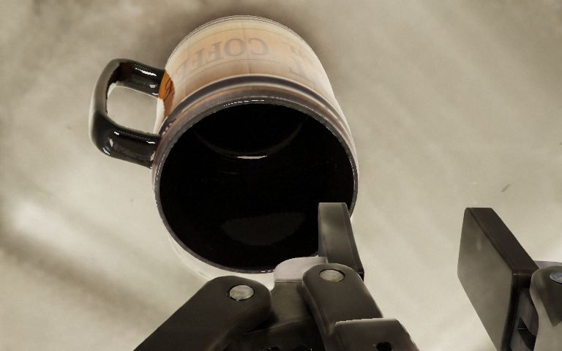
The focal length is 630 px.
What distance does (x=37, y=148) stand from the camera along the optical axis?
356 millimetres

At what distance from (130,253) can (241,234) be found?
0.118 meters

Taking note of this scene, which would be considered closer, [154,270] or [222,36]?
[222,36]

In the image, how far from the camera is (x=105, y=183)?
0.373m

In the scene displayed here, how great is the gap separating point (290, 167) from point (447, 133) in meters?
0.098

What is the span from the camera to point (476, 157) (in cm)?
38.6

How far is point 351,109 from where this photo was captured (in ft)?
1.192

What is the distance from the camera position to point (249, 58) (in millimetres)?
267

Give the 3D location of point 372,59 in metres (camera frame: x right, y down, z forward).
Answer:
(0.051, -0.064, 0.348)

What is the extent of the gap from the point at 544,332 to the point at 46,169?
1.019ft

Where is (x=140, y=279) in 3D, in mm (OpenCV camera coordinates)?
(-90, 67, 404)

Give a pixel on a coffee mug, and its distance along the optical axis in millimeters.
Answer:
[257, 118], 354 millimeters

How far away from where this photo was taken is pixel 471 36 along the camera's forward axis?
0.345 metres

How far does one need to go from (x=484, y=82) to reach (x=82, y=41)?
223 millimetres

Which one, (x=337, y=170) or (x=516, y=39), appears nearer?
(x=337, y=170)

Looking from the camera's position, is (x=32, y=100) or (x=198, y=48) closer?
(x=198, y=48)

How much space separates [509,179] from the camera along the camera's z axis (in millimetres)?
396

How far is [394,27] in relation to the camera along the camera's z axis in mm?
339
